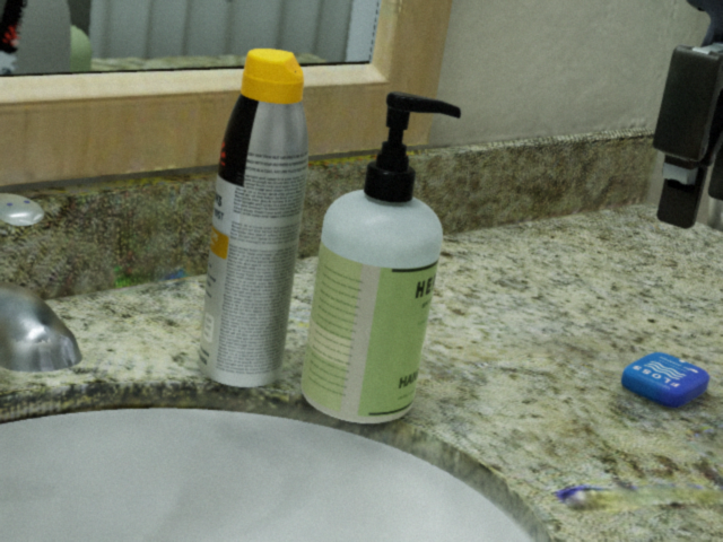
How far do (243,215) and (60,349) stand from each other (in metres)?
0.141

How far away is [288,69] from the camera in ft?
2.278

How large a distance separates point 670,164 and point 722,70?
2.45 inches

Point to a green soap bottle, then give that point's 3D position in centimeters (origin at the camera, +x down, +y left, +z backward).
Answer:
(363, 281), at (0.6, -0.1, -69.6)

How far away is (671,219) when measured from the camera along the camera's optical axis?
0.732 m

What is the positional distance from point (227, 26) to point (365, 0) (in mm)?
119

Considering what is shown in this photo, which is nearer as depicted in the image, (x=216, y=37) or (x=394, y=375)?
(x=394, y=375)

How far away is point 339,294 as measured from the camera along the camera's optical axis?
0.704m

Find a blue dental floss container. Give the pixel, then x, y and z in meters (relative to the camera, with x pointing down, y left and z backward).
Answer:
(673, 377), at (0.069, -0.201, -0.816)

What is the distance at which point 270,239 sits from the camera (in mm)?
718

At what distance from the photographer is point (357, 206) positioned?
0.700 m

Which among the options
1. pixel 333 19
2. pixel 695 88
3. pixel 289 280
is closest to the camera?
pixel 695 88

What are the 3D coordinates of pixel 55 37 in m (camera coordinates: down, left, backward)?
(-0.142, 0.186, -0.772)

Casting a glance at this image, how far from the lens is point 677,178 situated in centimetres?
71.2

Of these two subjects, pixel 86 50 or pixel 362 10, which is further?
pixel 362 10

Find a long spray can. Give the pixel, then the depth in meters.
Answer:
(240, 320), 0.734 meters

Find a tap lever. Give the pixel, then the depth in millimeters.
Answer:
(22, 212), 624 millimeters

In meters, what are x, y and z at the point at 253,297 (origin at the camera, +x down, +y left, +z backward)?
(0.015, 0.062, -0.729)

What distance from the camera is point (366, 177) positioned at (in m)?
0.705

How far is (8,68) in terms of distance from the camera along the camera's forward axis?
76.0cm

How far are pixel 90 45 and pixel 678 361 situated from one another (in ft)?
1.415
